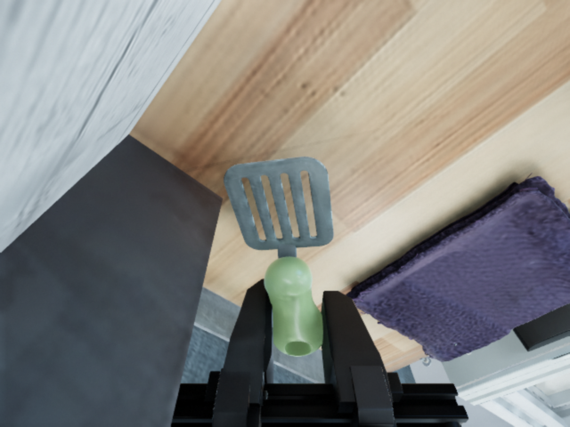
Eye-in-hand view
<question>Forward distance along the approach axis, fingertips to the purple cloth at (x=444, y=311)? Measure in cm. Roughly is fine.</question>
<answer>2 cm</answer>
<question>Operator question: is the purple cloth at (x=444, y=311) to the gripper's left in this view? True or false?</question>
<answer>False</answer>
